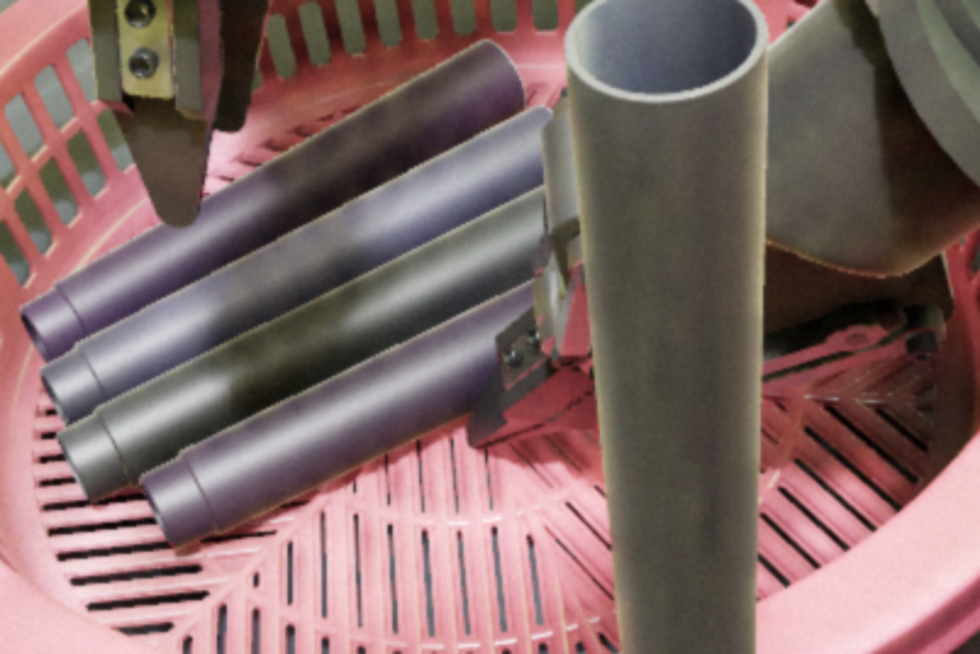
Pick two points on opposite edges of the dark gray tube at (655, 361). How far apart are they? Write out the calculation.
True size ≈ 2.3 cm
Edge pixels: (592, 361), (759, 361)
Apparent size = 759 − 592 = 167 px
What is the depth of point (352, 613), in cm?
42.3
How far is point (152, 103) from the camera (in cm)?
33.1
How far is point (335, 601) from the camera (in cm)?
42.5
